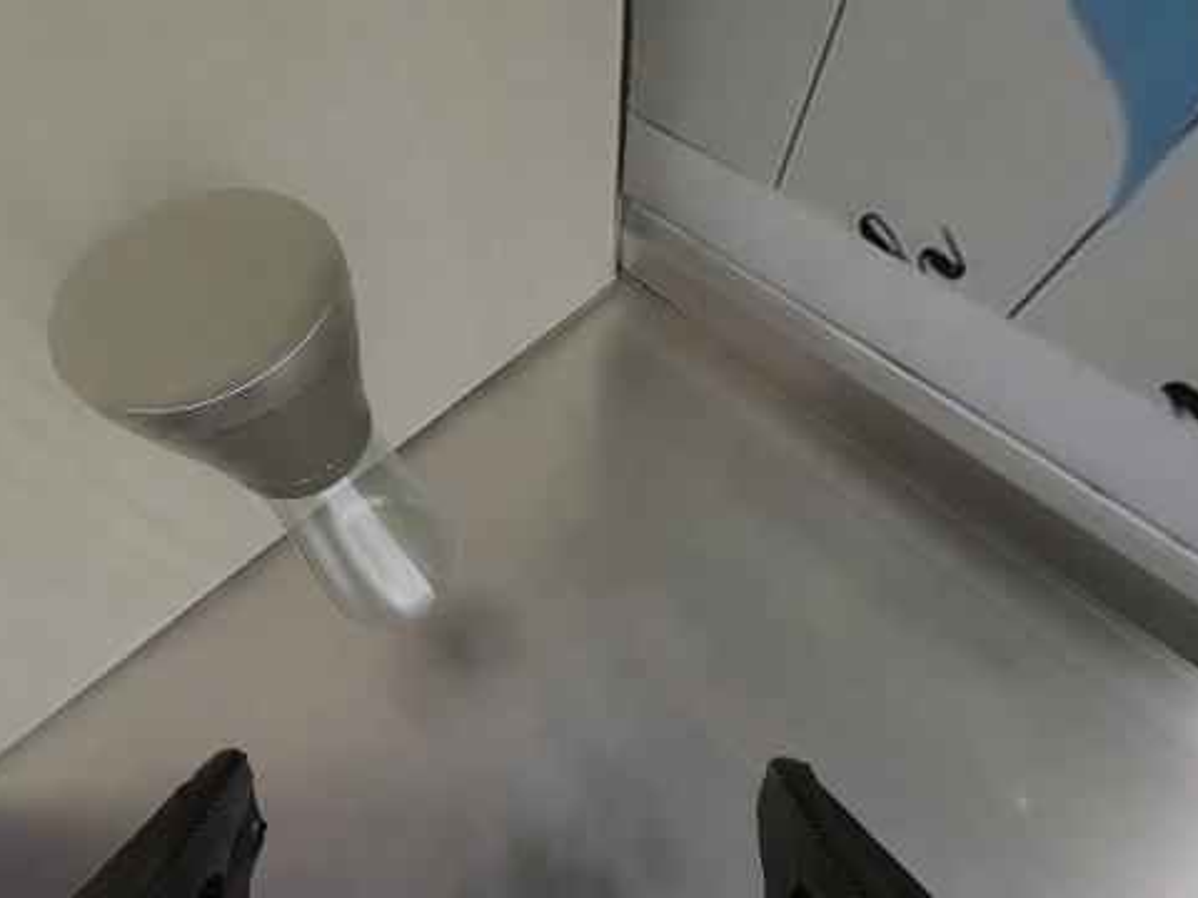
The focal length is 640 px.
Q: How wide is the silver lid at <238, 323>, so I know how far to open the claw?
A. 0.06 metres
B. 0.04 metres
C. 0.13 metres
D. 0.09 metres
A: A.
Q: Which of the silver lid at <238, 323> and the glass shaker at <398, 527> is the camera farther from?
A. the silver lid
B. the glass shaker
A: B.
